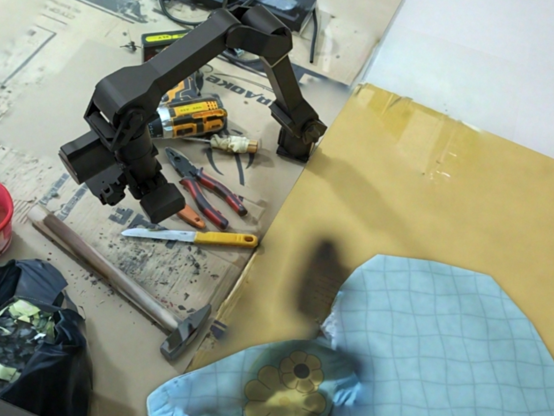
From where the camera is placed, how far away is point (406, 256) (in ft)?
4.205

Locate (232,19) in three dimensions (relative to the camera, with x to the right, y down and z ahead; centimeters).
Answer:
(-6.3, -26.5, 98.5)

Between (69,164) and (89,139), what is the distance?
0.046 metres

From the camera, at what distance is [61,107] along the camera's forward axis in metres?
1.394

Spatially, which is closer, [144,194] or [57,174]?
[144,194]

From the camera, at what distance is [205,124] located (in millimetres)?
1356

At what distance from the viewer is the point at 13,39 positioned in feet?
4.902

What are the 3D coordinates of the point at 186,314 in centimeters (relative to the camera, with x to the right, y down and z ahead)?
(-14.9, 17.5, 115.4)

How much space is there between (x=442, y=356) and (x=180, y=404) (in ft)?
1.426

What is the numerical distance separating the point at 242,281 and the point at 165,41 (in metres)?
0.542

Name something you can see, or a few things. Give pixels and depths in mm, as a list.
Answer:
- screwdriver (220, 141): 1361 mm
- yellow handled knife (194, 237): 1239 mm
- red plastic container (0, 239): 1134 mm
- wooden handled hammer (181, 341): 1092 mm

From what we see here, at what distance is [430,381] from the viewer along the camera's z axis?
1127 millimetres

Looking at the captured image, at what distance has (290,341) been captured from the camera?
1139mm

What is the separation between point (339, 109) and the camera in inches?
58.66

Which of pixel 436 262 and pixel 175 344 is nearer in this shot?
pixel 175 344

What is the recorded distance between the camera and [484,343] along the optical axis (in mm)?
1182

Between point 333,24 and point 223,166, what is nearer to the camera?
point 223,166

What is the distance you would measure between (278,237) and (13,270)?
45.6cm
